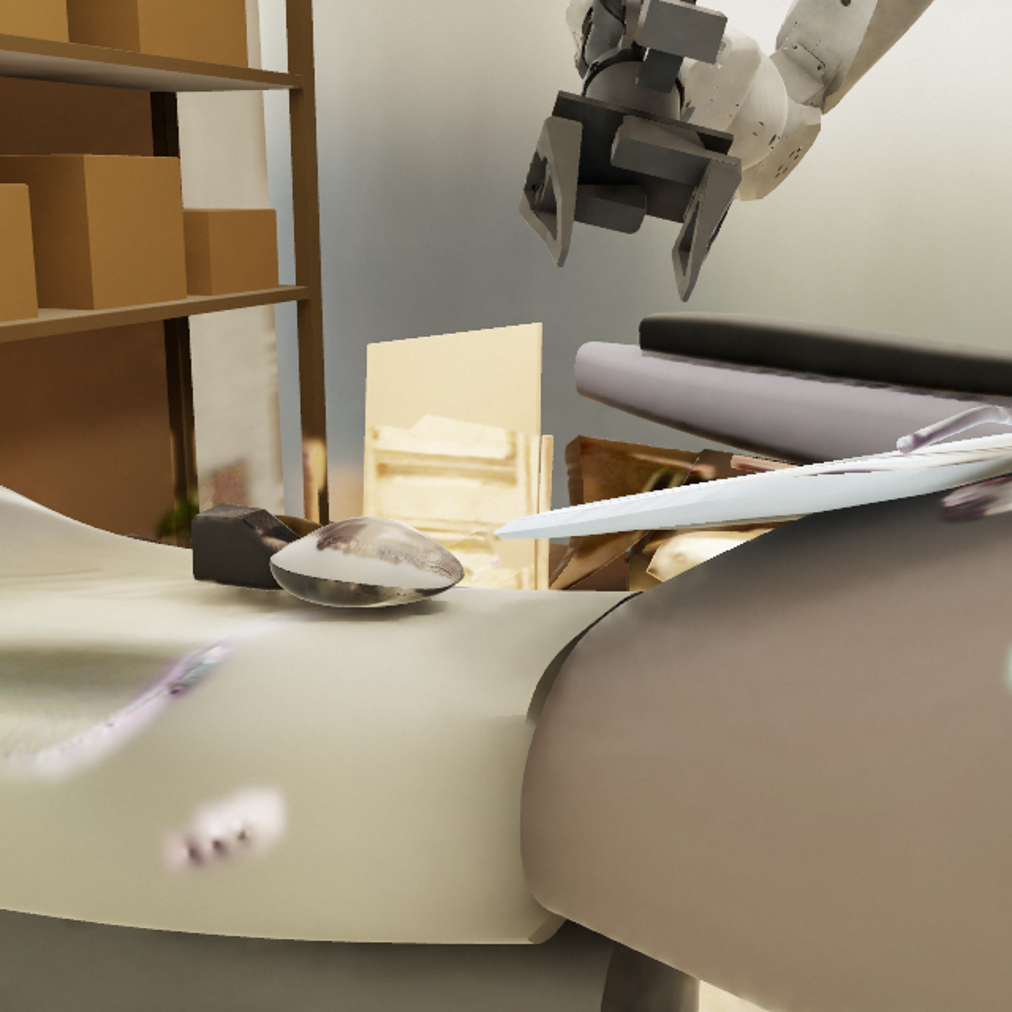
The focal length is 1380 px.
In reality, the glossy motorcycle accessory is 4.0 cm wide.
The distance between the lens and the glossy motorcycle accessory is 68.4 cm.
